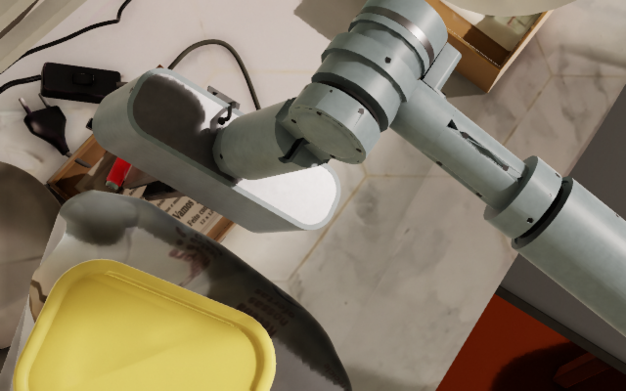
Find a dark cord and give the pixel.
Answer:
[199,45]

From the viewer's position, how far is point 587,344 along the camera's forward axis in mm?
1375

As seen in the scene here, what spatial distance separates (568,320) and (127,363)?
31.89 inches

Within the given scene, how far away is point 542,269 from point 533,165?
2.40 inches

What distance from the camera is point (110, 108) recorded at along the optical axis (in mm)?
799

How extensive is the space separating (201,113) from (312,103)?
14.7 centimetres

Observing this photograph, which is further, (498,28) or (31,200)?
(498,28)

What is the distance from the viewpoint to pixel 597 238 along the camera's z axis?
2.247ft

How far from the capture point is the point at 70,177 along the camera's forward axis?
38.72 inches

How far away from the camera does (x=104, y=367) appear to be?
65.6 centimetres

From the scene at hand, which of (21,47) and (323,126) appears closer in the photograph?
(21,47)

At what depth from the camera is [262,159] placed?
2.369ft

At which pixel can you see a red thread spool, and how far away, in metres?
(113,180), 0.971 metres

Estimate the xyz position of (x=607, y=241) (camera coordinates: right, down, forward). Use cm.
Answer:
(16.6, 2.6, 68.6)

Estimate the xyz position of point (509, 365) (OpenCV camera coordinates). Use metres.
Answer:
(0.291, 0.252, 1.811)

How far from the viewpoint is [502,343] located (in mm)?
1819

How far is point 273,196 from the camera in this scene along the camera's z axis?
0.803 metres

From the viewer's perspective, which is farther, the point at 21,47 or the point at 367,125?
the point at 367,125

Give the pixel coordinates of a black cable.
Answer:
(62,39)

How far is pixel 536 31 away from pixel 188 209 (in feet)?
1.109
